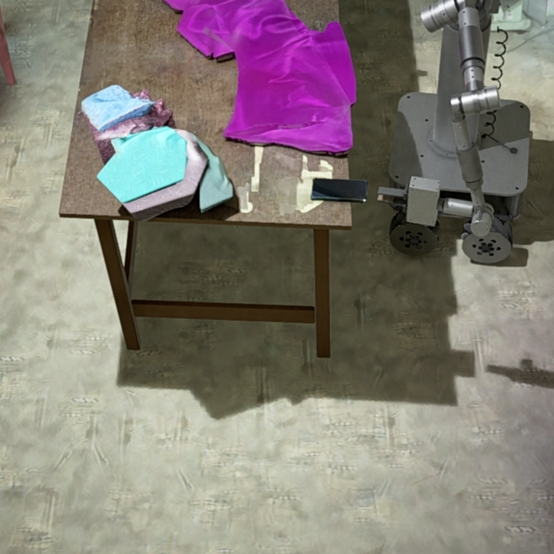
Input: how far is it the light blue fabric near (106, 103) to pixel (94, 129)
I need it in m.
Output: About 0.10 m apart.
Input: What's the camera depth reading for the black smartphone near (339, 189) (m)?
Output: The camera is 3.33 m from the black smartphone near (339, 189).
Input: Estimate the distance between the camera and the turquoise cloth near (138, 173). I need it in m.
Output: The depth is 3.20 m.
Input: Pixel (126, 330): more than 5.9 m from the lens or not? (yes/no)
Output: No
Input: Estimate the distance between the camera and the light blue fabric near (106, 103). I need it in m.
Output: Roughly 3.40 m from the viewpoint.
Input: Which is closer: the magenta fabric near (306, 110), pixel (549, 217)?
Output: The magenta fabric near (306, 110), by the look of it.
